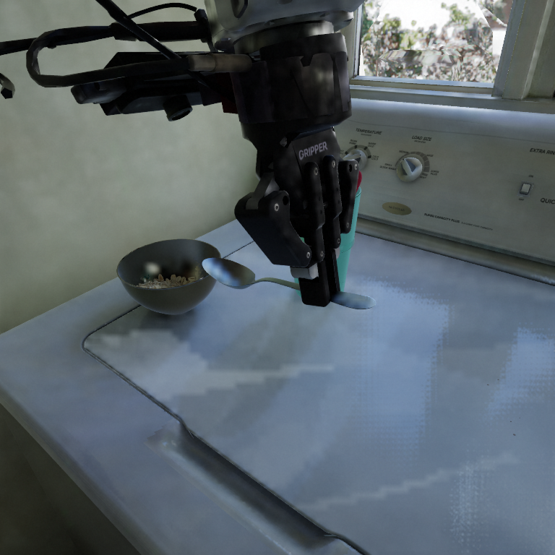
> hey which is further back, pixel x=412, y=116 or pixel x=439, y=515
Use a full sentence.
Of pixel x=412, y=116 and pixel x=439, y=515, the one sitting further away is pixel x=412, y=116.
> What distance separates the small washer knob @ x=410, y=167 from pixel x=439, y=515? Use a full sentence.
The real-world distance between the small washer knob @ x=410, y=167 and pixel x=439, y=515 is approximately 19 inches.
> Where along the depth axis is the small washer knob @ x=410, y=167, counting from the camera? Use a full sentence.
The small washer knob @ x=410, y=167 is at a depth of 25 inches.
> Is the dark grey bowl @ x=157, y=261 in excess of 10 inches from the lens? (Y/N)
Y
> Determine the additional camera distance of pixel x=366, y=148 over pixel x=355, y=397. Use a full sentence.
Seen from the camera, pixel x=366, y=148 lies further off than pixel x=355, y=397 by about 12 inches.
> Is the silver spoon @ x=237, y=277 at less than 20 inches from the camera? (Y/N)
Y
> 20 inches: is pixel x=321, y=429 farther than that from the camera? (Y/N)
N
